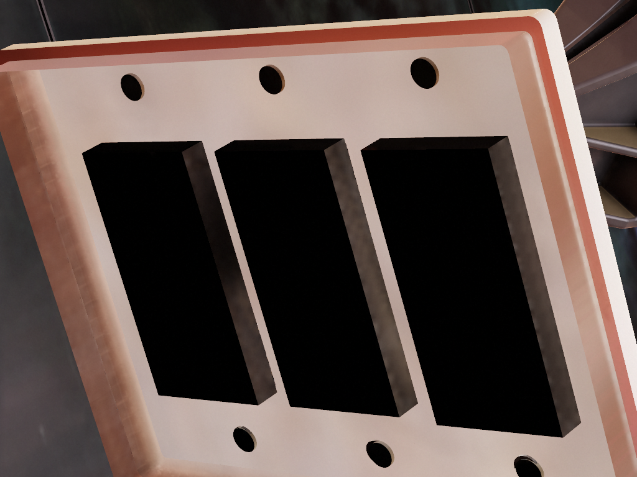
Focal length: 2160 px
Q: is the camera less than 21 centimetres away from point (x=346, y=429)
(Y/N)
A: N.
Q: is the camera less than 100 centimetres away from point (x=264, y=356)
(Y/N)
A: Y.
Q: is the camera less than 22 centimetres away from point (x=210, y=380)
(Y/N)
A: N.
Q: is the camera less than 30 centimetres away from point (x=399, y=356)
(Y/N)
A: N.
